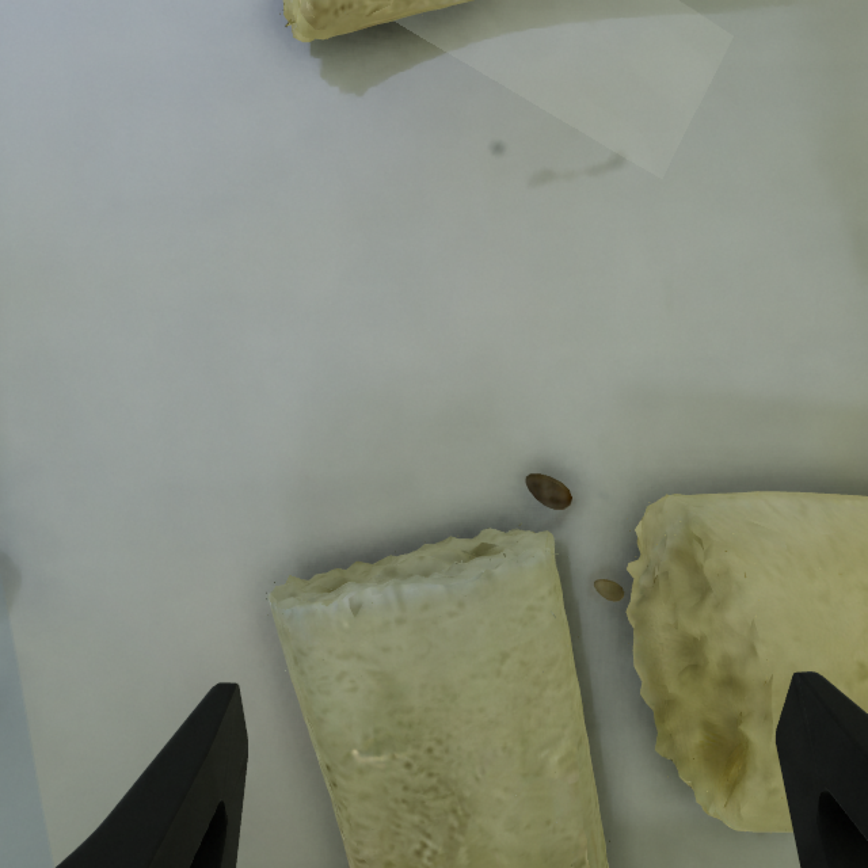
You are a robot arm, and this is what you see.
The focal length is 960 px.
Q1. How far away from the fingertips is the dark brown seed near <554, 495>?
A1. roughly 0.105 meters

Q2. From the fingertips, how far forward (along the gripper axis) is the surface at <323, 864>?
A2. 0.055 meters more.

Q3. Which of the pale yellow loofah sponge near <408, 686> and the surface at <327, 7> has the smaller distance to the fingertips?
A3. My pick is the pale yellow loofah sponge near <408, 686>.

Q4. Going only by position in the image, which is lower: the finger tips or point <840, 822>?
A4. Point <840, 822> is lower in the image.

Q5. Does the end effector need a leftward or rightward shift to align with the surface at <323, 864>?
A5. Left, judging by the image.

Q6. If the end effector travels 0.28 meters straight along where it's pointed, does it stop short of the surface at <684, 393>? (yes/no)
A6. no

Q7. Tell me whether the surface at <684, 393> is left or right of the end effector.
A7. Right, as far as I can tell.

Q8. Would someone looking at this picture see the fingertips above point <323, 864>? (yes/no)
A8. Yes.

